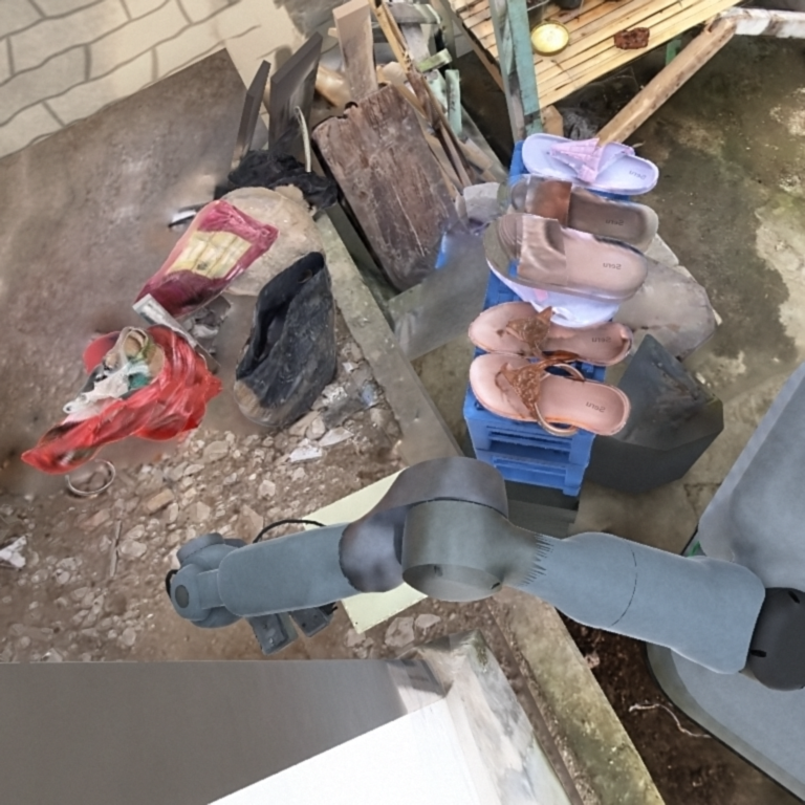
Operator: What is the width of the brown plank near 372,193 in cm? Digits only.
Robot: 21.5
Operator: Need to know how long the black bag near 267,388 is before moving on. Report lengths in cm. Digits only.
Robot: 31.0
Operator: In this image, is the peach sandal near 491,385 narrower than 10 cm? True or false?
Robot: True.
